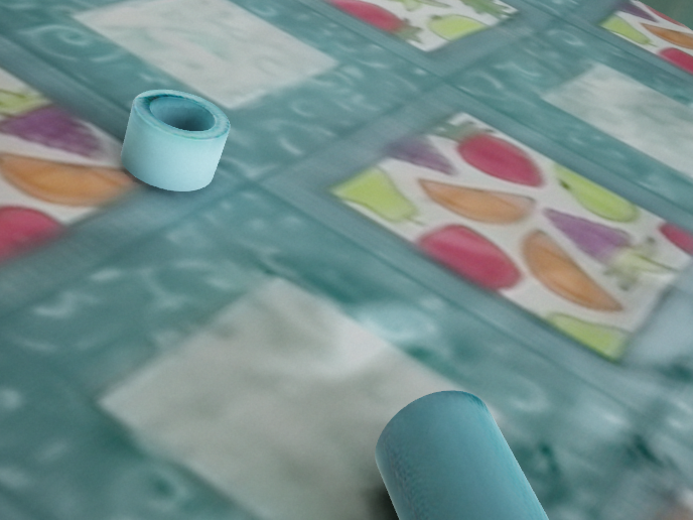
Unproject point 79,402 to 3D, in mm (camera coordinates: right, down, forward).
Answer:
(-44, 24, 191)

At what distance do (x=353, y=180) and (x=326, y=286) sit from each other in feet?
0.160

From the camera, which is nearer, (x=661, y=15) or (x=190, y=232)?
(x=190, y=232)

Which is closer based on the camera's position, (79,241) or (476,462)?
(476,462)

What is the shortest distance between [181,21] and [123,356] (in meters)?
0.151

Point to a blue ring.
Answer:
(166,150)

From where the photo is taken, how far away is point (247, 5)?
0.354 metres

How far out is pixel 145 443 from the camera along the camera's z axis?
188mm

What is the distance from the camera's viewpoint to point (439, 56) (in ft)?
1.214

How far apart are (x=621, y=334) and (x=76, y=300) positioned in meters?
0.125

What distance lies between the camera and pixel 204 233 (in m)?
0.244

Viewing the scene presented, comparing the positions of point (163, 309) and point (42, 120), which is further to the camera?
point (42, 120)

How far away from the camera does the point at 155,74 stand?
0.974ft

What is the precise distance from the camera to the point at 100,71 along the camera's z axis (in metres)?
0.289

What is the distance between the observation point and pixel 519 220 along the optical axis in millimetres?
295

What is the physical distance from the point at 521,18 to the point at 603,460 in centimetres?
24.2

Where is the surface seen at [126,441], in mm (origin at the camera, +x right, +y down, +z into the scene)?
(-36, 29, 187)

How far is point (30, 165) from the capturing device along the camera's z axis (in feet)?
0.800
